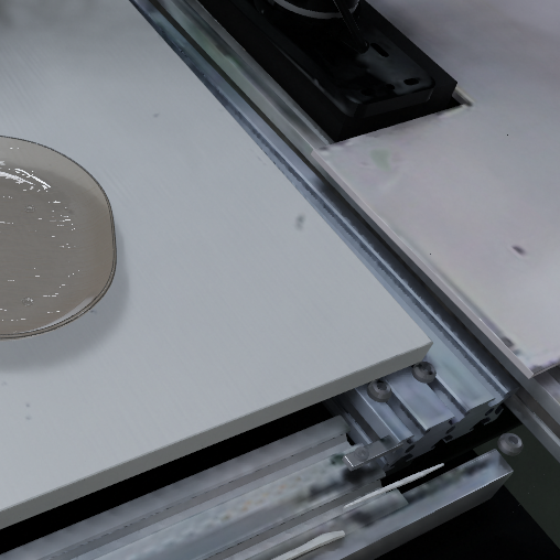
> Please tell me whether point (89, 73) or point (56, 474) is farther from the camera.
Point (89, 73), it's more distant.
> distance from camera to point (362, 128)?
Roughly 62.7 centimeters from the viewpoint.
> At what distance from the camera does point (173, 347) appear?
Roughly 46.6 centimeters from the viewpoint.
> What's the distance from my viewpoint to point (257, 397)?
Roughly 45.7 centimeters.
> how much further back is point (304, 89) compared to point (516, 374)
Approximately 10.7 centimeters.
